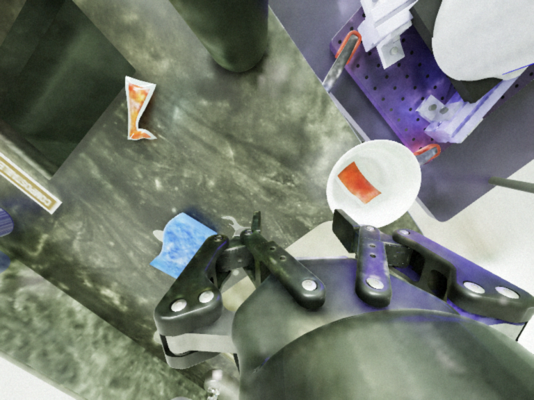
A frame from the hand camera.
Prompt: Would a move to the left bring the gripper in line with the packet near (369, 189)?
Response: Nope

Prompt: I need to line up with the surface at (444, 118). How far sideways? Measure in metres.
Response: I need to move sideways to line up with the surface at (444, 118), and the move is 0.284 m to the right.

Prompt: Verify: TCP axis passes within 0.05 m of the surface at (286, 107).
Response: Nope

